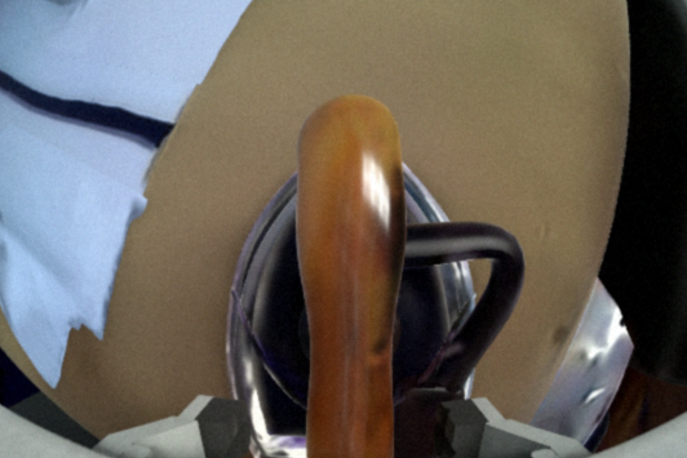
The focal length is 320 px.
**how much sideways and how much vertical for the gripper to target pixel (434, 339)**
Right 41 mm and up 11 mm.

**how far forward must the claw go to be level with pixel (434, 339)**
About 49 mm.

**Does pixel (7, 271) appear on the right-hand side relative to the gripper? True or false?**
False.

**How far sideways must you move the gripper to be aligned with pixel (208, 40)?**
Left 98 mm.

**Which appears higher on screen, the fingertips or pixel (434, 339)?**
Pixel (434, 339).

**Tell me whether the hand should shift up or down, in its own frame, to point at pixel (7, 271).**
Up.

